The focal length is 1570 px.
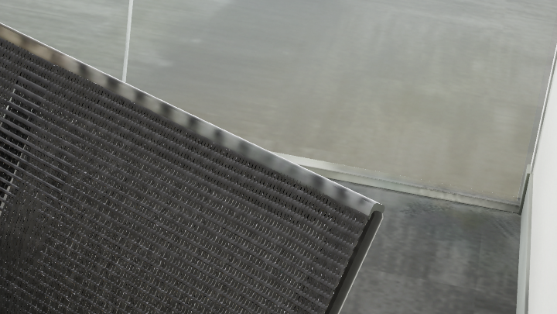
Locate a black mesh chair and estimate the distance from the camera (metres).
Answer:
(352, 221), 1.060 metres

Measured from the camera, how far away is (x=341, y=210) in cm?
106.9

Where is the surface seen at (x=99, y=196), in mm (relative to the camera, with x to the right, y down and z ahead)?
(-137, 30, 1206)

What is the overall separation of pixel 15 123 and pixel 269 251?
275mm

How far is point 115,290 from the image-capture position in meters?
1.185

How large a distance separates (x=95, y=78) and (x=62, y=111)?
0.039 m

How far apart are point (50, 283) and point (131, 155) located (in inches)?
4.85

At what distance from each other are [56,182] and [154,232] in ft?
0.354

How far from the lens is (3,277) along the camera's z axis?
1.254m

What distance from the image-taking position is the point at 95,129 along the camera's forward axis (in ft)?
3.996

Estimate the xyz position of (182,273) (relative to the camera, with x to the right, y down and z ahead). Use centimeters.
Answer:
(-7.0, 8.5, 114.7)

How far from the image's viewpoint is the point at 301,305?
1072 millimetres

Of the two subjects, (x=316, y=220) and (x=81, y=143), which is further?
(x=81, y=143)

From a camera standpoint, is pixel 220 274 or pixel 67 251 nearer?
pixel 220 274

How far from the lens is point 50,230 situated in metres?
1.228

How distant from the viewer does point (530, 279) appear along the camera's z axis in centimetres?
278.5

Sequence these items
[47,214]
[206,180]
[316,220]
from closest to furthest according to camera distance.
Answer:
[316,220], [206,180], [47,214]

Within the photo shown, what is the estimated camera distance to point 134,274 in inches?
46.28
